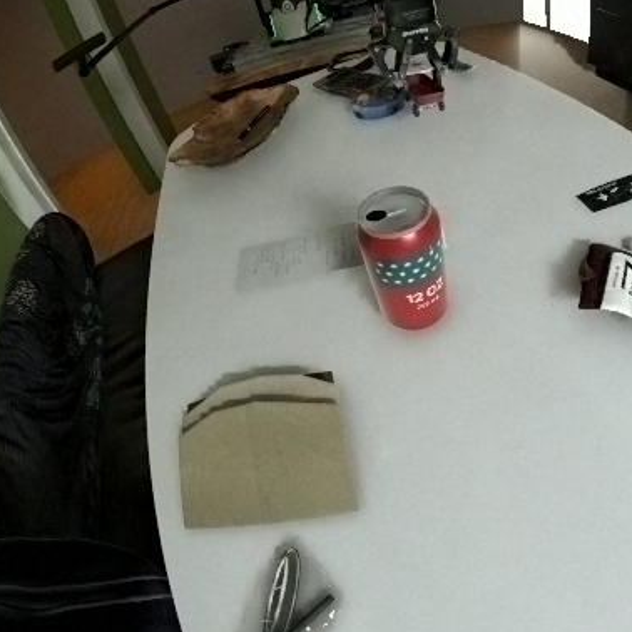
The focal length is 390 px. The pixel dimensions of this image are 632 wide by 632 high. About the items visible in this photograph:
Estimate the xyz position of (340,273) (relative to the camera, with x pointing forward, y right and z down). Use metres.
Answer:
(0.426, 0.026, -0.046)

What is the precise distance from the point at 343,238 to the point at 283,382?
0.192 metres

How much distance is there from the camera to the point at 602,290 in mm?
272

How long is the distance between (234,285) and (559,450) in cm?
38.6

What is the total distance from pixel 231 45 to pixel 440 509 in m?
1.455

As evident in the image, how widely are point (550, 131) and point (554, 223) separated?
0.703 feet

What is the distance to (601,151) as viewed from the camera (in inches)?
15.91

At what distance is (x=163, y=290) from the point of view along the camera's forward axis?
20.38 inches

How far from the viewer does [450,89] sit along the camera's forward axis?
0.617 meters

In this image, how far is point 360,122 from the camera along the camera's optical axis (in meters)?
0.624

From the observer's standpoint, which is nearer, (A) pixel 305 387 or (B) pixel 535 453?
(B) pixel 535 453

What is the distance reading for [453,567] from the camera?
0.229 m

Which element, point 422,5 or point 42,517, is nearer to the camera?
point 422,5

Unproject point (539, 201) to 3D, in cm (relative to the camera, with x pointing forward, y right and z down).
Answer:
(39.0, 25.7, -13.2)

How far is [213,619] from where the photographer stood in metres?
0.257

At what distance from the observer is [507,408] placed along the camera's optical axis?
281 mm

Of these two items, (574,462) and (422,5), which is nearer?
(574,462)
